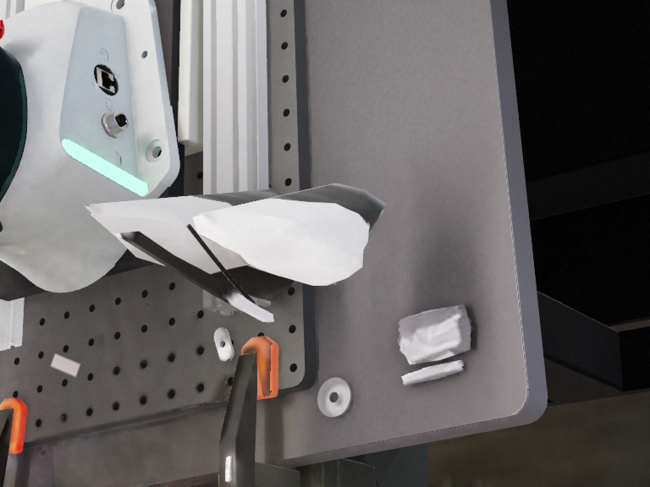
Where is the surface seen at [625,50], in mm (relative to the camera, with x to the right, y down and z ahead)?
(324, -209, 1480)

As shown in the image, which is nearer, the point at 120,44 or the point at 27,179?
the point at 27,179

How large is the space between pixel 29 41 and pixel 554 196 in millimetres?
797

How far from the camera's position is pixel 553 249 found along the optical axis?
1611 millimetres

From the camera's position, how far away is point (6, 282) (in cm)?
99.8

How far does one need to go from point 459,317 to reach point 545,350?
0.601 meters

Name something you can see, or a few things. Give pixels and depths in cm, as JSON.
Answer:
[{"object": "small white oblong plate", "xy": [223, 335], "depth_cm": 90.1}, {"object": "crumpled packet", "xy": [451, 337], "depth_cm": 80.7}, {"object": "washer", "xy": [334, 383], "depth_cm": 85.6}]

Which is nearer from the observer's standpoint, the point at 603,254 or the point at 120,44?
the point at 120,44

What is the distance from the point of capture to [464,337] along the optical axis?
804 millimetres

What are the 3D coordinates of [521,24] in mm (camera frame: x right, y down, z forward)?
(225, -250, 1567)

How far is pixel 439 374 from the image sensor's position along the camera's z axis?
81.0 centimetres

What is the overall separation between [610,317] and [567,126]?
225mm

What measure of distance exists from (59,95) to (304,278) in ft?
0.836

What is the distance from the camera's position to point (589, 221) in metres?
1.594

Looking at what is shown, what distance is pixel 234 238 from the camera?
691 mm

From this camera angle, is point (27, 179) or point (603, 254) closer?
point (27, 179)

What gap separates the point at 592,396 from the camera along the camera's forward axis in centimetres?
156.1

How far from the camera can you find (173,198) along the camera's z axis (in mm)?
817
